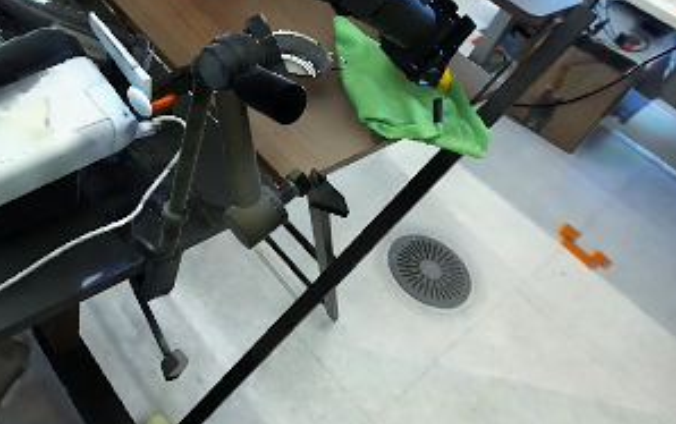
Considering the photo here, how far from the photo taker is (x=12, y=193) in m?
0.39

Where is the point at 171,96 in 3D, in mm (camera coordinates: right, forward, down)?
(-177, 581, -122)

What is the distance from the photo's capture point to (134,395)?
1132 mm

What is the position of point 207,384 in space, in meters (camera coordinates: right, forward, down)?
(-0.279, 1.203, 0.354)

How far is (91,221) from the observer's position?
0.48 metres

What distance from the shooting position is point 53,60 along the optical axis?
422 millimetres

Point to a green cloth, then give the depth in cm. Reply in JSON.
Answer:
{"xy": [436, 123], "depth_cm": 76.3}

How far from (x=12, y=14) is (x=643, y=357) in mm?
1687

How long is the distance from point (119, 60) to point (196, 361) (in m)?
0.92

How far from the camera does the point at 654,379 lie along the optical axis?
165.0 cm

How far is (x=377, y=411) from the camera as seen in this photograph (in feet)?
4.30

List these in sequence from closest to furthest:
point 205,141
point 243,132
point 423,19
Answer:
point 243,132 → point 205,141 → point 423,19

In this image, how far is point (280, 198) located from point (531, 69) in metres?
0.66

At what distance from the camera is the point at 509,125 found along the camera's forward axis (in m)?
2.20

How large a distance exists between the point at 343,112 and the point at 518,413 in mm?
976

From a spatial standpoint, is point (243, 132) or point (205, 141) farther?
point (205, 141)

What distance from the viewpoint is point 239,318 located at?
4.343 feet
